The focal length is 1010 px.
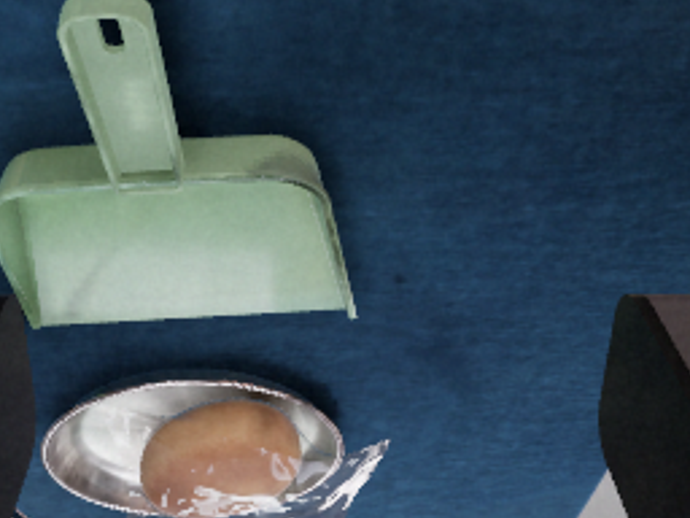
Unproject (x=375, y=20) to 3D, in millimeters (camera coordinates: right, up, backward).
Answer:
(9, 70, -292)

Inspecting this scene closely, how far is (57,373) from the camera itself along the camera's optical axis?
440 mm

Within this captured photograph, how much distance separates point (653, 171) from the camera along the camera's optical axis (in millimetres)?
356

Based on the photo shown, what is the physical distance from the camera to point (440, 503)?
22.60 inches

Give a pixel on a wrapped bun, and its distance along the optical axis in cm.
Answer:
[222,454], 42.9 cm

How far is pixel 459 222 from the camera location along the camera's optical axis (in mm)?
372

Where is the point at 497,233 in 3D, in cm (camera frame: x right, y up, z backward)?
(5.6, 1.0, -37.9)

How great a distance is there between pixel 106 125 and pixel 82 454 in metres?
0.250

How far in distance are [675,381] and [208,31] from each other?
0.219 meters

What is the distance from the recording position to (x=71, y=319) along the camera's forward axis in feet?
1.320

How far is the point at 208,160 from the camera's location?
314mm

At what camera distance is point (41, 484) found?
1.727ft

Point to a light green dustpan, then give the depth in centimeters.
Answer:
(260, 195), 34.8 centimeters

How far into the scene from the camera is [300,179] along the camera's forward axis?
0.310 meters
